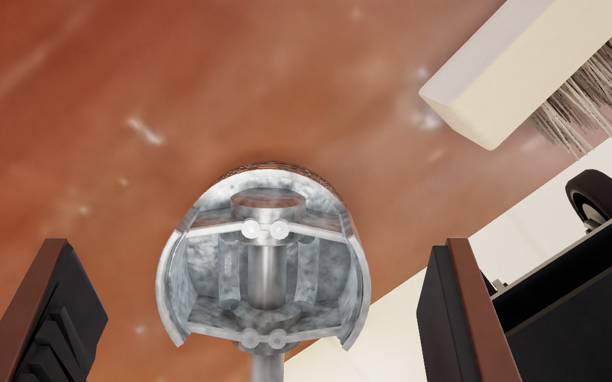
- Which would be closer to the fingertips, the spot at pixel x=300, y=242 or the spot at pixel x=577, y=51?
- The spot at pixel x=300, y=242.
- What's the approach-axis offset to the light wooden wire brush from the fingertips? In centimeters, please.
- 3.1 cm.
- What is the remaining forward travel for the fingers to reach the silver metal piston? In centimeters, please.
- 2.1 cm.
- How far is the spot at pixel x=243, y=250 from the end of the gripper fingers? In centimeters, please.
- 2.7 cm.
